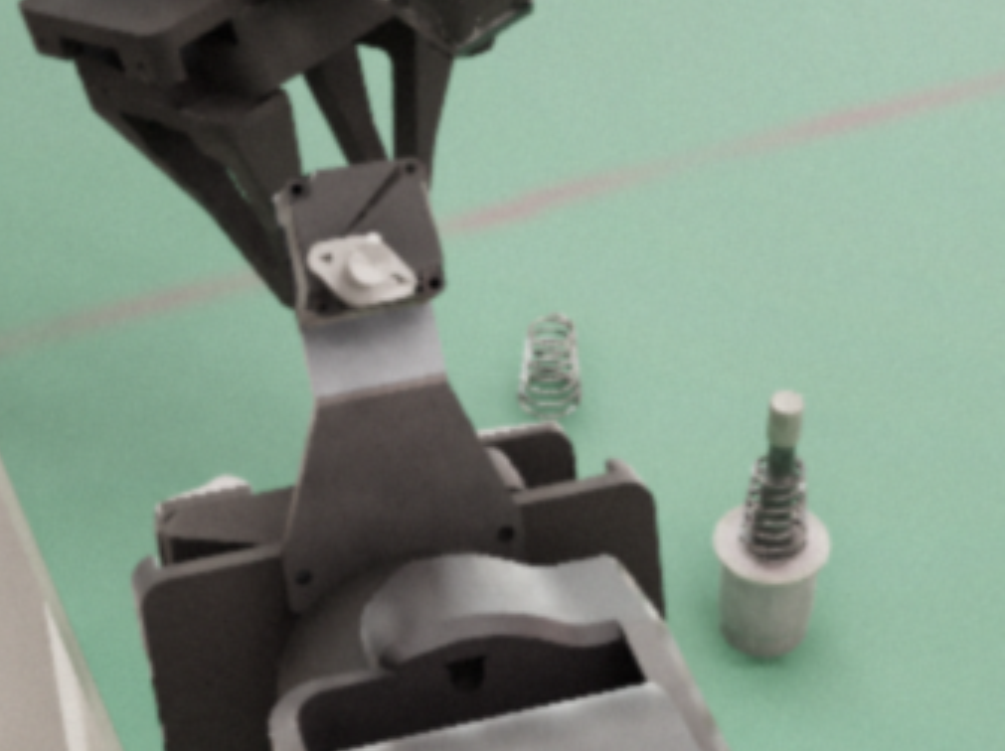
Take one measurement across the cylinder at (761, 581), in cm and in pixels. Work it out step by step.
Physical span ≈ 2.6 cm
Edges: (719, 576), (816, 589)
Span in pixels = √((816 - 719)² + (589 - 576)²) = 98 px
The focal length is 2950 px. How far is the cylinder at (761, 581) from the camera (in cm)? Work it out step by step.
Depth = focal length · physical span / span in pixels = 2950 · 2.6 / 98 = 78.3 cm
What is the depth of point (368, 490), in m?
0.554
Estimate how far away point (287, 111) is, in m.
0.733
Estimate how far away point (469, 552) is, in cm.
56.8
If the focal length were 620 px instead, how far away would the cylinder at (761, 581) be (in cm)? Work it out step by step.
Depth = focal length · physical span / span in pixels = 620 · 2.6 / 98 = 16.4 cm
